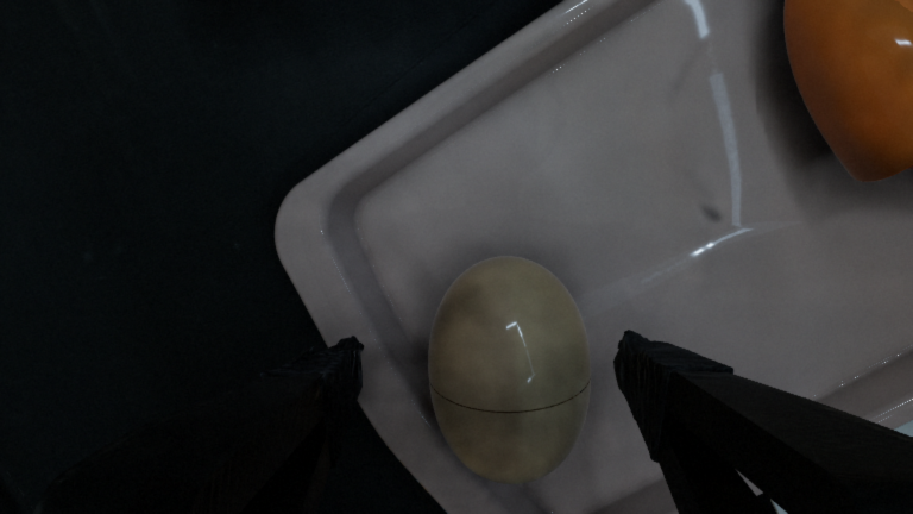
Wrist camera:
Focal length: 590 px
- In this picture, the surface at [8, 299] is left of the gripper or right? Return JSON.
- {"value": "left"}
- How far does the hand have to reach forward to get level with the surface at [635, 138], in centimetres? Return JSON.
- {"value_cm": 3.8}
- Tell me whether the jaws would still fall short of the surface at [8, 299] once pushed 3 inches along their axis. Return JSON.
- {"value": false}
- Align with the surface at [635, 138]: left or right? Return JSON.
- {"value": "right"}
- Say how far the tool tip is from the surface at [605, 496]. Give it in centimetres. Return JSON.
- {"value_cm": 7.8}
